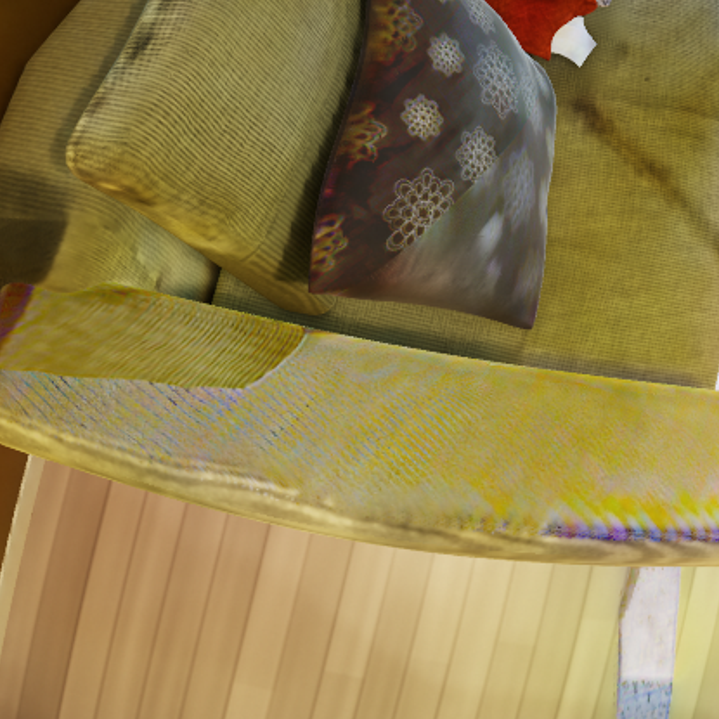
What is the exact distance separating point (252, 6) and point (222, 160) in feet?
0.53

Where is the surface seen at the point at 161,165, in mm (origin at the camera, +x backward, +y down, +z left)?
(-683, -175, 186)

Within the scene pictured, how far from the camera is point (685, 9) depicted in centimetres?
116.5

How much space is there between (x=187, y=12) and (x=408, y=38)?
0.27 meters

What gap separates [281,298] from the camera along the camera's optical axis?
3.308 ft

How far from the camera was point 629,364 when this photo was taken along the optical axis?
43.89 inches

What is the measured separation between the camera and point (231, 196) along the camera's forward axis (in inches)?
30.23

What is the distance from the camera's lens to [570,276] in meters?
1.12

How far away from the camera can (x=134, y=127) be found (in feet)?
2.14

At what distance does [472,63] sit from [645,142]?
1.421ft

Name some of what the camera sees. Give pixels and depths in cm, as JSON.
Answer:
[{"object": "dark flower pillow", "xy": [388, 220], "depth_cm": 79.8}]

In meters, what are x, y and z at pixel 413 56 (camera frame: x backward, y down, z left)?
(-0.814, -0.340, -0.060)

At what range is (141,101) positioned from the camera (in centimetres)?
65.4

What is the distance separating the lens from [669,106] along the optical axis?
114.5 centimetres
